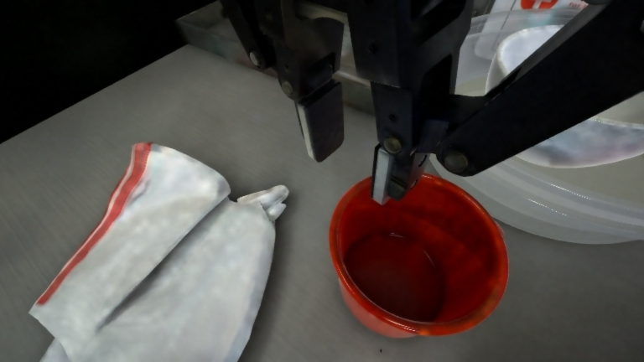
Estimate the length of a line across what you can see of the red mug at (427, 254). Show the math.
Physical span ≈ 8.8 cm
Edges: (332, 259), (507, 250)
Span in pixels = √((507 - 332)² + (259 - 250)²) = 175 px
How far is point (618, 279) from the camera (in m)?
0.19
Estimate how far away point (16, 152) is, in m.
0.31
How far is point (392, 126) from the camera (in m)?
0.07
